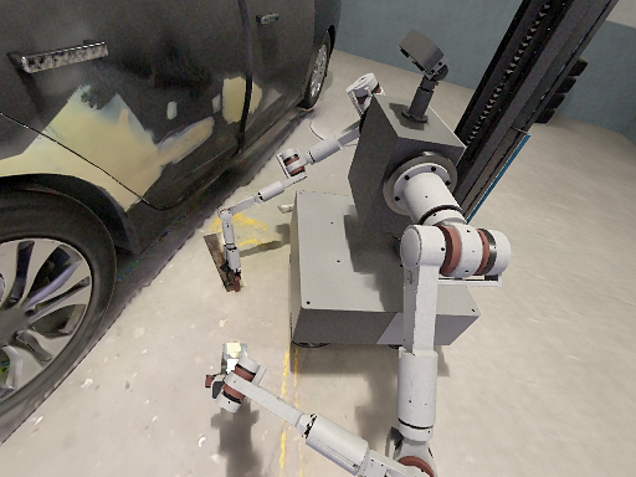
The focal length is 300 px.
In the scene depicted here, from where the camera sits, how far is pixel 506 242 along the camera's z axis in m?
0.53

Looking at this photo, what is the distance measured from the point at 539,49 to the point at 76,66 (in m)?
0.97

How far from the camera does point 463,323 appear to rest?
37.27 inches

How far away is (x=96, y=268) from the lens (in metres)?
0.92

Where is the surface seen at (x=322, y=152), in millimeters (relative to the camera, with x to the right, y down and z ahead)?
(17, -341, 1185)

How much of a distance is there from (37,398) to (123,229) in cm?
53.6

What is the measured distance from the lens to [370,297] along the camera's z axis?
35.07 inches

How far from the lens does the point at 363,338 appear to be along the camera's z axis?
3.164ft

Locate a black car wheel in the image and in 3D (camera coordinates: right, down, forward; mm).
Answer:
(36, 209), at (-642, -67, 685)

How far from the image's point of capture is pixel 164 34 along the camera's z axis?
0.86 m

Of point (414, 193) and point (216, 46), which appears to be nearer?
point (414, 193)

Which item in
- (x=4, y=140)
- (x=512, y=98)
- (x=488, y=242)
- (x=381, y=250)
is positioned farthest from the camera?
(x=381, y=250)

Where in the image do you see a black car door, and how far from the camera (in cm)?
[278, 68], 163.8 cm

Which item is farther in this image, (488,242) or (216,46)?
(216,46)

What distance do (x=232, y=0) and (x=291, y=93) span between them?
3.192 feet

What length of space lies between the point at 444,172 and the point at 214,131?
3.237 feet

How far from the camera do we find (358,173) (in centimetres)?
90.3

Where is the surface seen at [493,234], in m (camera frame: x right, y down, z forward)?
(0.314, -0.008, 0.537)

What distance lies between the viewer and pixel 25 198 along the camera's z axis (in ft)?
2.17
